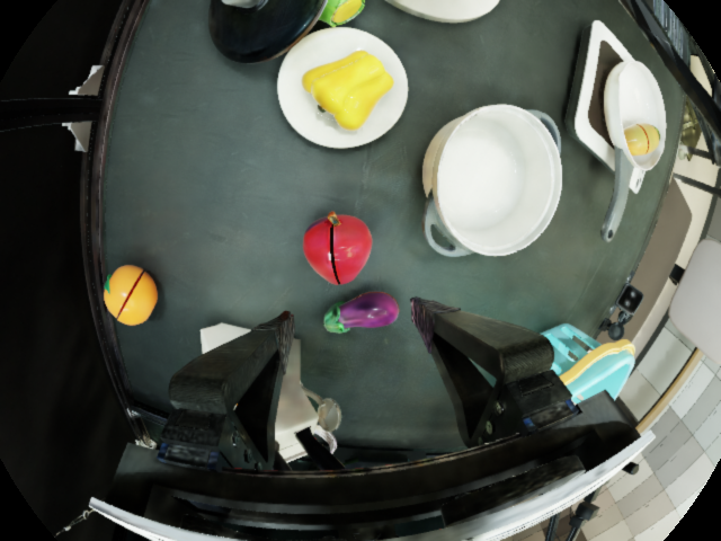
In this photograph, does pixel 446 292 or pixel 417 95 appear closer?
pixel 417 95

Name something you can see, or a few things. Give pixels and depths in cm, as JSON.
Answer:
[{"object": "orange", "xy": [145, 286], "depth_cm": 20.9}, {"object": "red fruit", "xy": [354, 251], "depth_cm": 19.7}, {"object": "purple eggplant", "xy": [340, 313], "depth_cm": 25.3}, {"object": "white pot", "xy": [474, 207], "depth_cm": 24.1}, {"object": "white pan", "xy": [622, 92], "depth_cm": 16.0}]

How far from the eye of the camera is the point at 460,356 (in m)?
0.116

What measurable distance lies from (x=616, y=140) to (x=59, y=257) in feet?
1.802

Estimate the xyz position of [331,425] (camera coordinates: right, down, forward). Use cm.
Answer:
(-2.5, 13.3, 21.5)

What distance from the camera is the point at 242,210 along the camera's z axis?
223 mm

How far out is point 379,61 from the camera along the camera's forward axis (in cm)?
16.3

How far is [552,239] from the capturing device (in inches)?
10.57

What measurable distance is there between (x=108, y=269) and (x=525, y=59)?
1.601ft

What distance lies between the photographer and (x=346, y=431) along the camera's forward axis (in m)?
0.377

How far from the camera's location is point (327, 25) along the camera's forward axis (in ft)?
0.530

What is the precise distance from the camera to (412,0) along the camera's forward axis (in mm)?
147

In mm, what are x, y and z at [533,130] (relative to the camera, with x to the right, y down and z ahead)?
(136, -110, 171)

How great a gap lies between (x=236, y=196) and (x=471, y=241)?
19.7 cm

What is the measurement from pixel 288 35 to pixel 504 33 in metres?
0.194

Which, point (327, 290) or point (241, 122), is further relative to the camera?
point (327, 290)

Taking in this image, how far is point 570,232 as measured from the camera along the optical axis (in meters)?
0.267

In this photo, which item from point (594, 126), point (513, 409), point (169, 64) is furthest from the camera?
point (594, 126)
